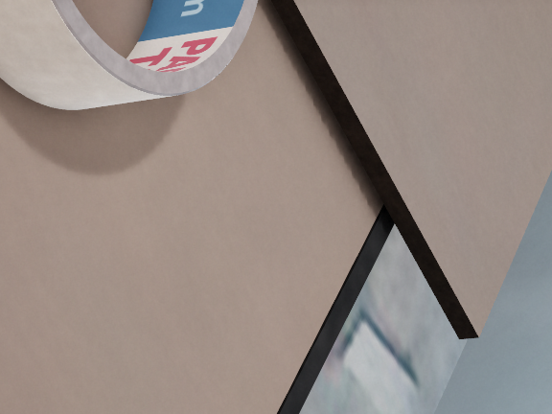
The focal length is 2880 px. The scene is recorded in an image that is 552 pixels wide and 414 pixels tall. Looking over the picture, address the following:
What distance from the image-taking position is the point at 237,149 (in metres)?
0.627

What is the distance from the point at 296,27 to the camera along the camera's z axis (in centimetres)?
64.2

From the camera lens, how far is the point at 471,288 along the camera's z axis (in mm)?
688

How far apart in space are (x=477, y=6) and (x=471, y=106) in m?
0.026

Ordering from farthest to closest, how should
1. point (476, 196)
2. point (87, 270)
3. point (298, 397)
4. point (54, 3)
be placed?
point (476, 196), point (298, 397), point (87, 270), point (54, 3)

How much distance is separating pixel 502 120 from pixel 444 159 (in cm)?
3.2

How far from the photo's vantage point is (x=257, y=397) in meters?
0.624

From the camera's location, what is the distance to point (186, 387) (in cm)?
60.2

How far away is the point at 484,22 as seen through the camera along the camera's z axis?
70.8 centimetres

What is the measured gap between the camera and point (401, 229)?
2.209 feet

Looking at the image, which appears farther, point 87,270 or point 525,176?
point 525,176

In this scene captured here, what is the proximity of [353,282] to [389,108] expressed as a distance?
0.135 feet

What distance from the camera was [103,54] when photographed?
1.796ft

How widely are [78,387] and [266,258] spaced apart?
0.076 metres

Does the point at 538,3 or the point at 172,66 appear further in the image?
the point at 538,3

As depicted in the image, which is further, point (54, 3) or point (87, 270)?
point (87, 270)

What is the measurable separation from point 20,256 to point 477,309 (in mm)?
163

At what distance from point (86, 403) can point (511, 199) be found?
0.172 metres

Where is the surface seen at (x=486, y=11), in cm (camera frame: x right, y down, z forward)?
(5.2, -4.8, 70.9)

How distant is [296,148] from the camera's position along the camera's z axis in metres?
0.647

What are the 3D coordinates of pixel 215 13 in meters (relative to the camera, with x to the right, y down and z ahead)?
(-0.013, -0.040, 0.592)

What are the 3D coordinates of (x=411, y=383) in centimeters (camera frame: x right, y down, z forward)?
(10.7, 13.9, 227.1)

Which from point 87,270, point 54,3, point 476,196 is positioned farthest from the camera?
point 476,196
